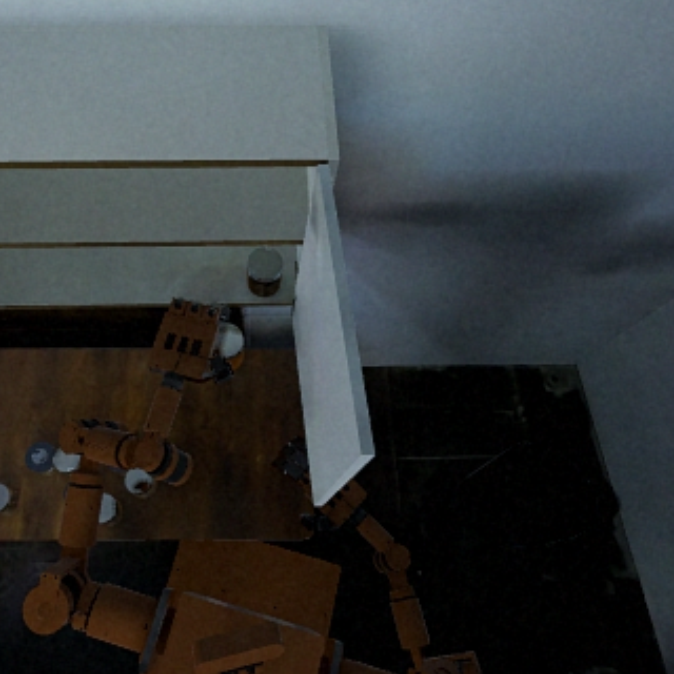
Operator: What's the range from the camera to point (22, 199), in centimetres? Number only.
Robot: 122
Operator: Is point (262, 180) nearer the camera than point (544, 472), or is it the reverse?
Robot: point (262, 180)
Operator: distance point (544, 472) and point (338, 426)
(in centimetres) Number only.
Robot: 208
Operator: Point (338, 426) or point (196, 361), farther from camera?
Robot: point (196, 361)
